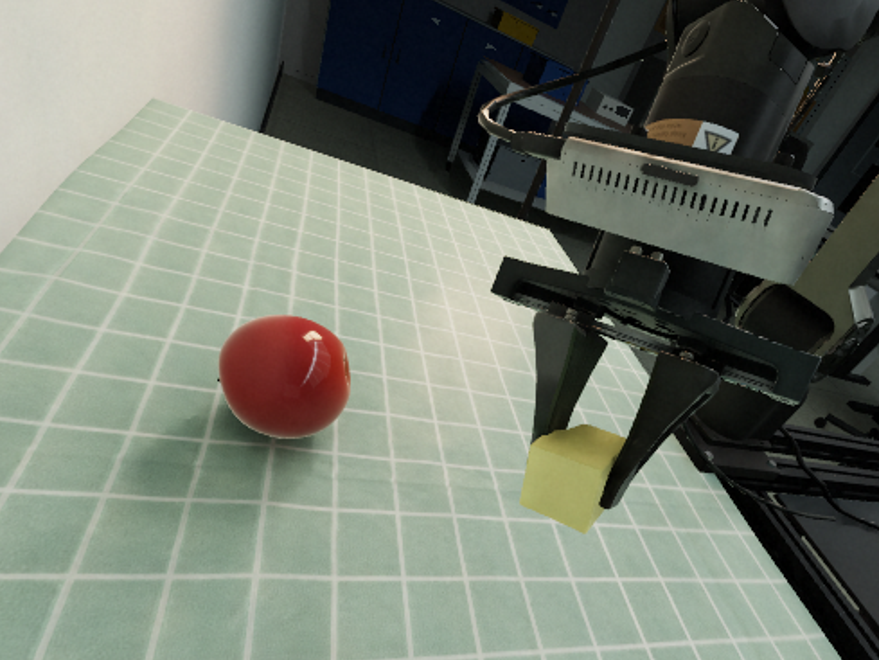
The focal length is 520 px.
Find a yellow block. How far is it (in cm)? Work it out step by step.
Location: (558, 484)
Edge pixels: (554, 519), (583, 424)
Size in the image = √((583 − 554)² + (519 − 424)²) = 99 px
Physical size ≈ 4.5 cm
Depth = focal length × physical size ÷ size in the image = 520 × 4.5 ÷ 99 = 23.6 cm
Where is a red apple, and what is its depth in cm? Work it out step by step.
Location: (302, 371)
Edge pixels: (284, 314), (284, 438)
Size in the image = 438 − 314 = 124 px
Physical size ≈ 7.6 cm
Depth = focal length × physical size ÷ size in the image = 520 × 7.6 ÷ 124 = 31.9 cm
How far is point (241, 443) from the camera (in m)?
0.33
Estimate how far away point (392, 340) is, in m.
0.48
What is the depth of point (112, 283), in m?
0.39
